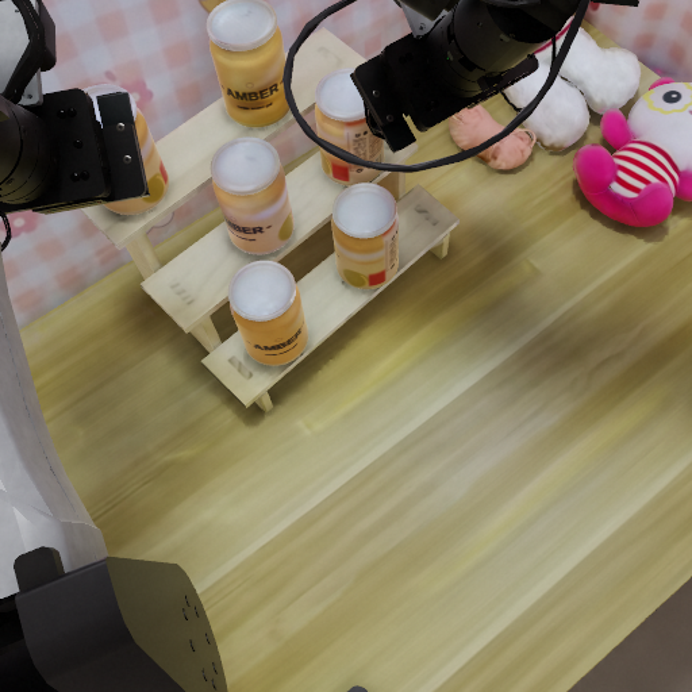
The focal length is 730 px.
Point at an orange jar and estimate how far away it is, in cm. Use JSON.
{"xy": [353, 223], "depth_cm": 66.6}
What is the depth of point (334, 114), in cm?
64.2
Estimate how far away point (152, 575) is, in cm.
24.8
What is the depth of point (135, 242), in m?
0.67
